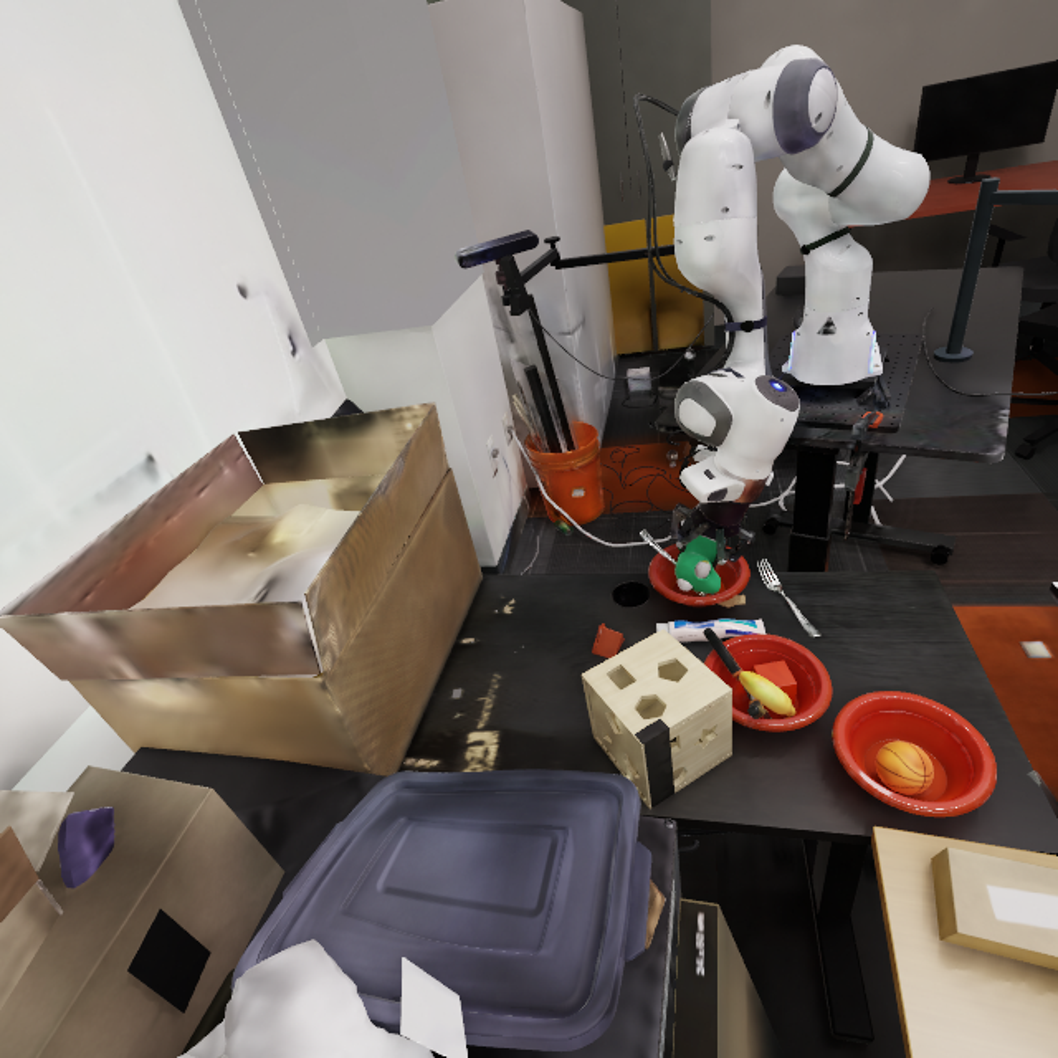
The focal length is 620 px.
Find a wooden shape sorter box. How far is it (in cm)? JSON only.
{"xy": [643, 711], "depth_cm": 93.8}
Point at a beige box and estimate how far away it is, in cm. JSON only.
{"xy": [1002, 888], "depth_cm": 61.5}
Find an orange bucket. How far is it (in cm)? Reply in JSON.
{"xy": [561, 476], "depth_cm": 253.3}
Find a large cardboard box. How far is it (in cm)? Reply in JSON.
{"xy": [389, 645], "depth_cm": 90.8}
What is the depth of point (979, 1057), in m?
0.553
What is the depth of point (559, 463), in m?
2.493
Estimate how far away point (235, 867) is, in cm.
66.9
